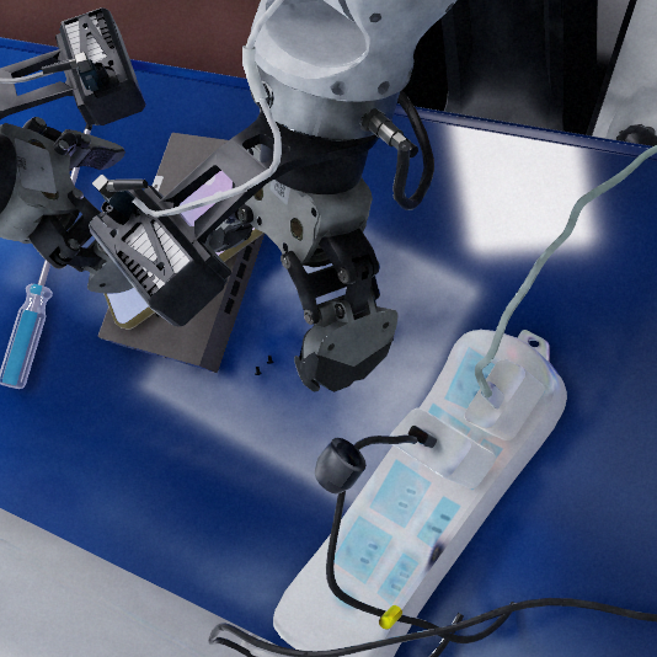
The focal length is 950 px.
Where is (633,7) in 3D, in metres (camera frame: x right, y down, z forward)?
(0.345, -0.363, 1.053)

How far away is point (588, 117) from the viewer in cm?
121.5

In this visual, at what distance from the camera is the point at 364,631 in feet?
1.919

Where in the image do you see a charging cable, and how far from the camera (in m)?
(491, 356), 0.500 m

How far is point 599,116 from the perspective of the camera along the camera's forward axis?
1.042 metres

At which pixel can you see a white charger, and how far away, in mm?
(428, 449), 541 mm

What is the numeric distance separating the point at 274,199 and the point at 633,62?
26.46 inches

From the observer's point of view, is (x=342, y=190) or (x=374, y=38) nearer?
(x=374, y=38)

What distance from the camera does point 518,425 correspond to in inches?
22.25

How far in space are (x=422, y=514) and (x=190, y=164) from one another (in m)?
0.345

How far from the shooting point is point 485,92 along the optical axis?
121.5 centimetres

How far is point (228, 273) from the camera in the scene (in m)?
0.460

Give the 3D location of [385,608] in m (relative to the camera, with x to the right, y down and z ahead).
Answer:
(0.035, 0.172, 0.583)

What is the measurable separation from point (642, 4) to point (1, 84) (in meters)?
0.756

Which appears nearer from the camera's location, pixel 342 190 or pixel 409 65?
pixel 409 65

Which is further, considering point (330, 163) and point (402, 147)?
point (330, 163)

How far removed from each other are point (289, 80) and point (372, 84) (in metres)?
0.039

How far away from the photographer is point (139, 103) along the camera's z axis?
581 mm

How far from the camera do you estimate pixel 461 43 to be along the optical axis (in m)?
1.188
